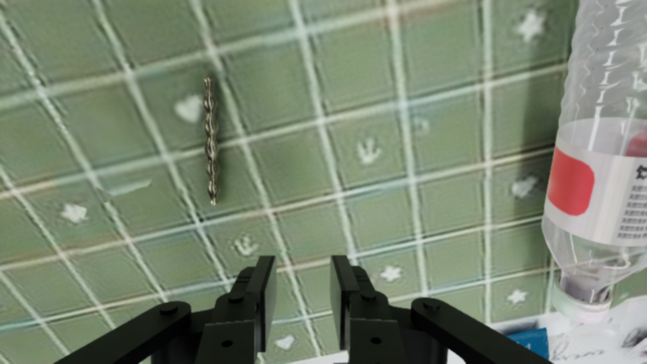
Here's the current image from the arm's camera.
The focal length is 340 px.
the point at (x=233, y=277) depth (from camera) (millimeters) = 247
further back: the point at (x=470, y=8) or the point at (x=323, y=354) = point at (x=323, y=354)
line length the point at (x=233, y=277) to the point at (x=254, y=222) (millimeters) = 51
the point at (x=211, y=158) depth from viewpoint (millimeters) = 199
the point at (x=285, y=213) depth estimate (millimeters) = 225
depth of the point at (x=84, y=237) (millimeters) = 226
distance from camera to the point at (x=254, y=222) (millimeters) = 227
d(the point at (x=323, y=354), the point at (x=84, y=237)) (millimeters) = 202
